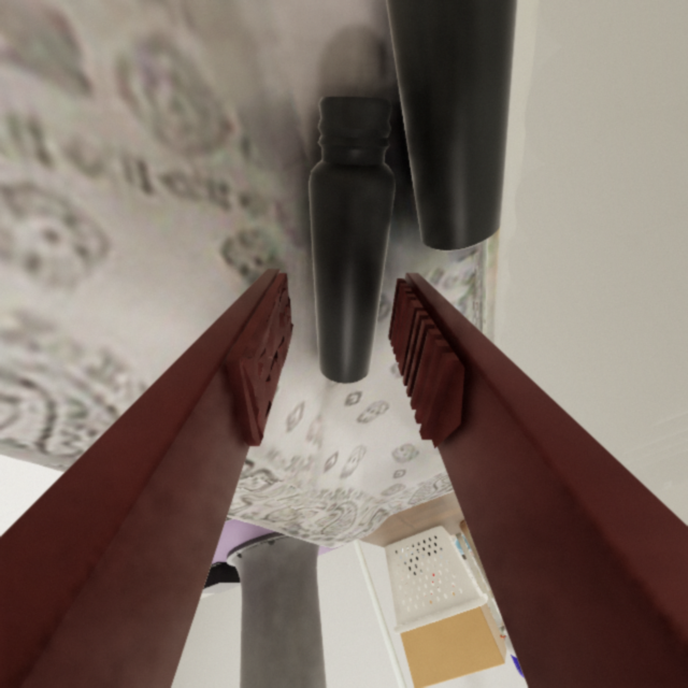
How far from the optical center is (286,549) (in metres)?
0.589

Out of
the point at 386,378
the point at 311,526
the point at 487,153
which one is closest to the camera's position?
the point at 487,153

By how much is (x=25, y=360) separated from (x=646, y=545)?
0.384 ft

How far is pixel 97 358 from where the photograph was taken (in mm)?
75

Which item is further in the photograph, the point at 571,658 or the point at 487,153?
the point at 487,153

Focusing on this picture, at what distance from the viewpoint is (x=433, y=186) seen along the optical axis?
0.065m

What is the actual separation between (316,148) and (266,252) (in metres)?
0.032

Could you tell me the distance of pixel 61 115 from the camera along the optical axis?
0.055 metres

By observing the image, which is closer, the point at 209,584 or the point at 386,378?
the point at 386,378

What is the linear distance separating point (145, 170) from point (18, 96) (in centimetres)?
2.1

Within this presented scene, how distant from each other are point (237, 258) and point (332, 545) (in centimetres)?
28.4

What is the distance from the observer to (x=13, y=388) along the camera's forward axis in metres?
0.067

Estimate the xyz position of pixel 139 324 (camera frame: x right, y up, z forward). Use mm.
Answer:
(-63, 6, 79)

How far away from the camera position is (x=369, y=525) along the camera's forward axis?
24.3cm

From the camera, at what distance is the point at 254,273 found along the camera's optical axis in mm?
87

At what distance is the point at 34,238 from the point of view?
2.44 inches

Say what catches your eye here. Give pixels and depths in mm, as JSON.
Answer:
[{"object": "white plastic basket", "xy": [420, 617], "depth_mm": 392}, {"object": "black container", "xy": [350, 124], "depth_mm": 54}]

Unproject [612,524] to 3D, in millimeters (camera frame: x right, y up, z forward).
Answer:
(21, -14, 20)
